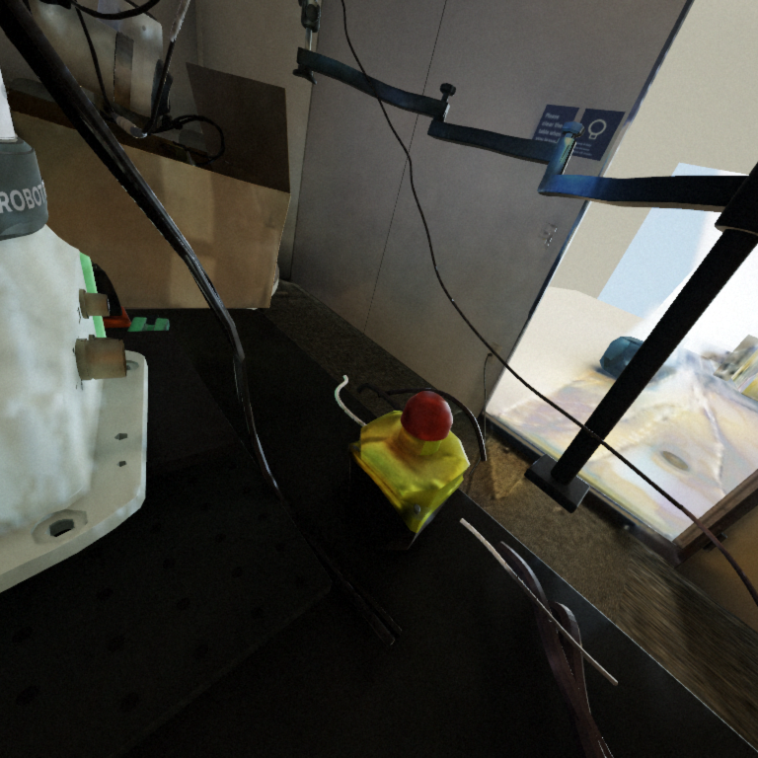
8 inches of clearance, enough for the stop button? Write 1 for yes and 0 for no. 1
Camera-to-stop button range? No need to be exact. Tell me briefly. 8 inches from the camera.
